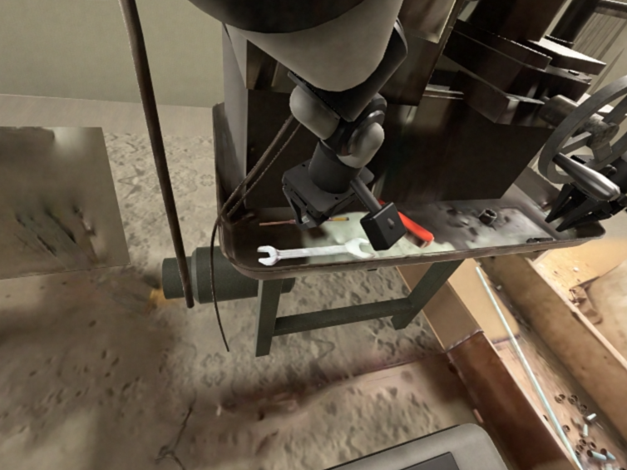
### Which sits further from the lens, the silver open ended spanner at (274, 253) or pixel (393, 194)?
pixel (393, 194)

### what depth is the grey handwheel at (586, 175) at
about 31.4 cm

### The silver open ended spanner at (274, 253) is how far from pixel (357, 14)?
about 37.5 cm

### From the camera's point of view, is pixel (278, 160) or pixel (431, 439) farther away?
pixel (431, 439)

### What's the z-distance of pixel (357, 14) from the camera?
about 6.4 cm

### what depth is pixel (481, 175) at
about 58.2 cm

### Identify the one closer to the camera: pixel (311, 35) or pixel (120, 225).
pixel (311, 35)

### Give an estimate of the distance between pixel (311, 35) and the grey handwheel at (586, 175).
about 38.8 cm

